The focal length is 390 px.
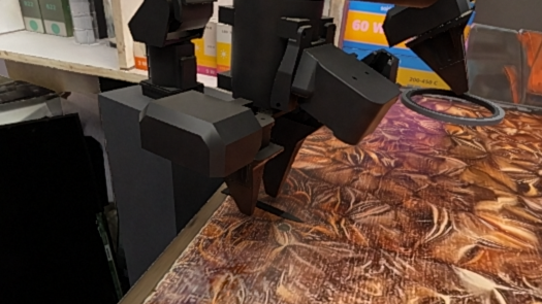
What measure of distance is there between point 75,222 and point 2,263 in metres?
0.158

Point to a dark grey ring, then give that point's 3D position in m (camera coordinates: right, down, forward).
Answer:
(407, 93), at (0.132, -0.052, 0.376)

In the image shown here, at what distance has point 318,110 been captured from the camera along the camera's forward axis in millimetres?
234

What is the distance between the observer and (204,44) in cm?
82.9

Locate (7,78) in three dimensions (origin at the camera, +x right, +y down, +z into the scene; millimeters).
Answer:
(-744, -191, 1157)

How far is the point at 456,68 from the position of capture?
0.373 m

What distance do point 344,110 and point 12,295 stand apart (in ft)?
2.954

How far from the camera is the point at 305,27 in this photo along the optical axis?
0.750 ft

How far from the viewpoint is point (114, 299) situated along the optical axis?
0.951 m

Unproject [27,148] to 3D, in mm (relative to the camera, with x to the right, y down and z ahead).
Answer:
(-493, 5, 809)

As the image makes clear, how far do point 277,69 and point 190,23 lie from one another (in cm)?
29.1

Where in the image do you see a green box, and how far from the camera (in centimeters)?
[34,19], 109.0 centimeters

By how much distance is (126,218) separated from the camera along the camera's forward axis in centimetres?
62.1

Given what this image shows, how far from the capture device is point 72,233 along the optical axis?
2.873ft

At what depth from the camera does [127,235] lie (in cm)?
63.8
